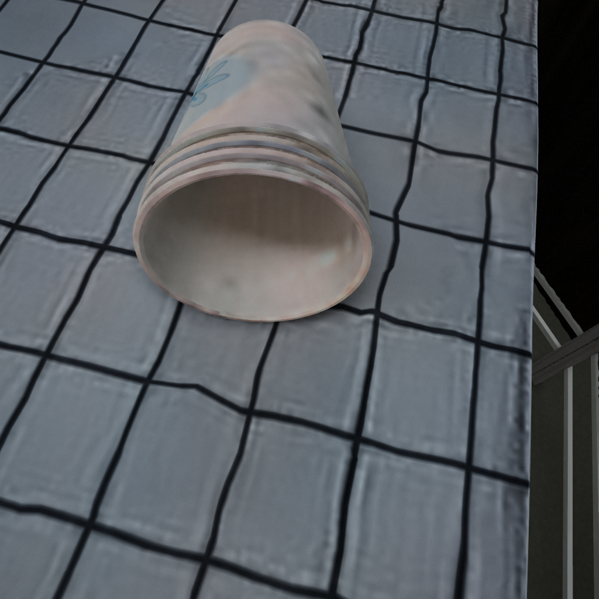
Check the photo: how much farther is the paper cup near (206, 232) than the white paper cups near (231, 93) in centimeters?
Around 3.7 cm.
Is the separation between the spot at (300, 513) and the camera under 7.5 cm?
No.
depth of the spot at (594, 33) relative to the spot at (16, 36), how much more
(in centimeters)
Around 36.0 cm.
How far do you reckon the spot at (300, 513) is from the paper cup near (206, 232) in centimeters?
Around 10.5 cm.
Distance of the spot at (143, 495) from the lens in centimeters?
Around 14.9 cm.
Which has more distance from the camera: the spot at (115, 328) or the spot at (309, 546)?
The spot at (115, 328).
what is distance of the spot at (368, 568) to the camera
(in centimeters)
Around 14.3 cm.
